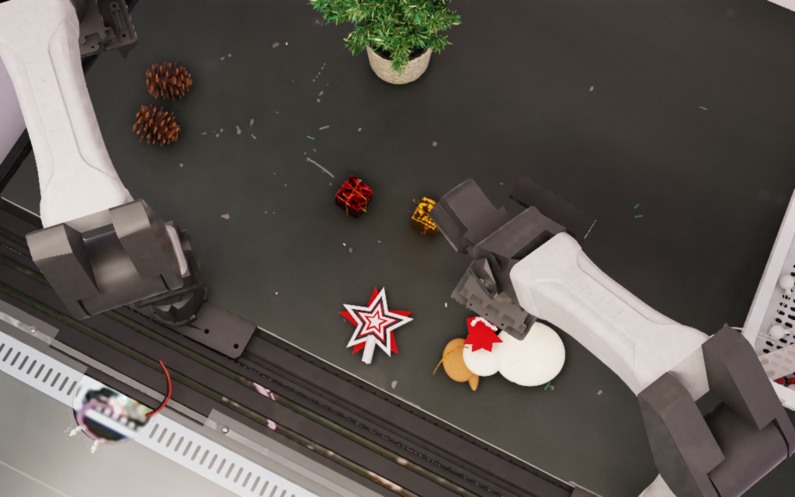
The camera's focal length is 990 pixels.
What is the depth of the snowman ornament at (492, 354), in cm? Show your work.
True span ~ 14.0 cm
Edges: (444, 350), (564, 361)
Span in pixels = sqrt((564 - 444)**2 + (361 - 350)**2) = 121 px
Depth = focal length * true span / span in pixels = 990 * 14.0 / 121 = 114.5 cm
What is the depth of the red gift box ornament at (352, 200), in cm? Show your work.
True span ~ 4.2 cm
Edges: (345, 212), (364, 183)
Span in pixels = sqrt((364 - 345)**2 + (212 - 183)**2) = 35 px
Depth = focal length * true span / span in pixels = 990 * 4.2 / 35 = 118.8 cm
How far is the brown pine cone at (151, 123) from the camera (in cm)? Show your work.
True span ~ 5.2 cm
Edges: (136, 119), (178, 131)
Span in pixels = sqrt((178 - 136)**2 + (131 - 119)**2) = 44 px
Depth = focal length * true span / span in pixels = 990 * 5.2 / 44 = 117.0 cm
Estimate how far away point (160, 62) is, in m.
1.28
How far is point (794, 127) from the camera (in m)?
1.26
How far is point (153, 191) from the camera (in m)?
1.23
